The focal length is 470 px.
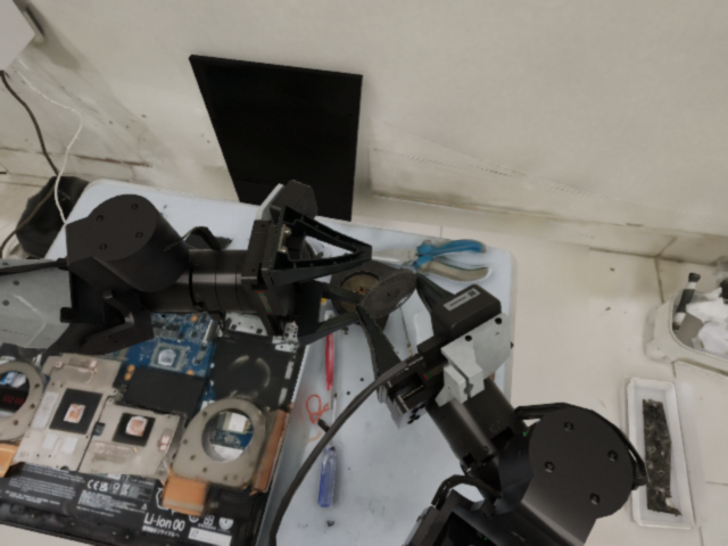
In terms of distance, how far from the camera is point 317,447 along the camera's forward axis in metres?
0.295

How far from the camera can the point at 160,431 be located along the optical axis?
0.487 meters

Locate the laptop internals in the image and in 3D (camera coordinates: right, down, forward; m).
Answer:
(118, 448), at (-0.250, 0.179, 0.480)

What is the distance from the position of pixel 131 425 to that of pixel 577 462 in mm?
430

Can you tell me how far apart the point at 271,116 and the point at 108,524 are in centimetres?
55.7

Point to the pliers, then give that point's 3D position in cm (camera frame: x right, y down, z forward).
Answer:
(423, 253), at (7.8, -2.6, 61.3)

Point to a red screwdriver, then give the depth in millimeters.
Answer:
(330,373), 545 millimeters

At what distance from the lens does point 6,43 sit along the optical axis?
631mm

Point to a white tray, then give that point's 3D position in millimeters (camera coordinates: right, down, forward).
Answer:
(661, 395), at (506, 208, 802)

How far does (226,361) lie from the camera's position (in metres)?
0.534

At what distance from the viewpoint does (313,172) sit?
2.580 feet

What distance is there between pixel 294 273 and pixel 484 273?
31.5 centimetres

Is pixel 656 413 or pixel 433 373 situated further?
pixel 656 413

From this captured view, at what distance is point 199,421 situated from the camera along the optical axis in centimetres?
49.7

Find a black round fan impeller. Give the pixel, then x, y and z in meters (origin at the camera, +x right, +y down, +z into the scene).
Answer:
[389, 292], at (0.023, 0.018, 0.419)

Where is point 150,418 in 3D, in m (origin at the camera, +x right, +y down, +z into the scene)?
(-0.223, 0.152, 0.493)

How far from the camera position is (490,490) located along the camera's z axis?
290 millimetres

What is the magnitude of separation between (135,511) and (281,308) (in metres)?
0.273

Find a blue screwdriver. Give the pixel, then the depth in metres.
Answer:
(328, 480), 0.490 metres

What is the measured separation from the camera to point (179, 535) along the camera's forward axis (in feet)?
1.522

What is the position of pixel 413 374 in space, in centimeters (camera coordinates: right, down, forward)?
(3.7, 7.6, 35.0)

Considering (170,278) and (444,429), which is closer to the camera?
(444,429)
